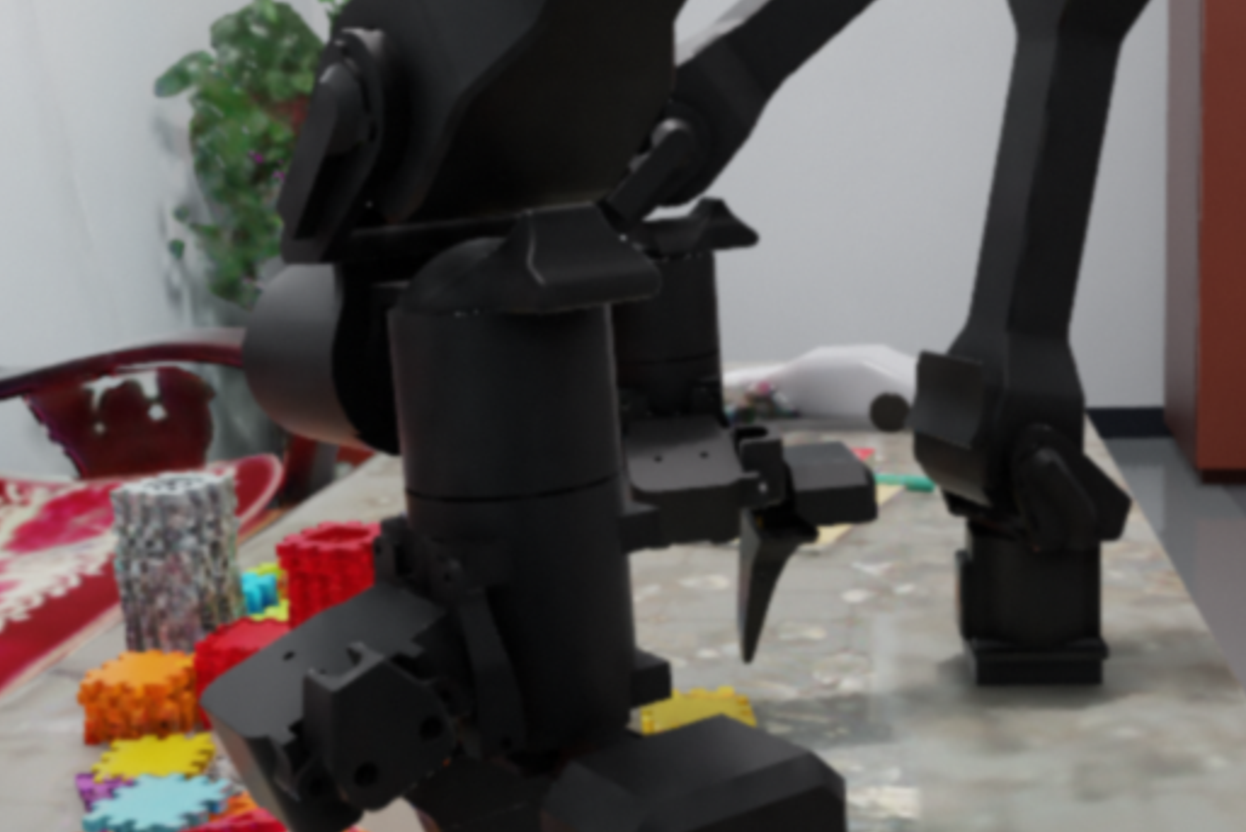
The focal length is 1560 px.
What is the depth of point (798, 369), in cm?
145.6
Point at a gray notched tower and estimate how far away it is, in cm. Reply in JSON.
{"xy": [190, 488], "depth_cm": 84.8}
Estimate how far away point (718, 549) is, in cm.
108.0
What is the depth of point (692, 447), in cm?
68.1
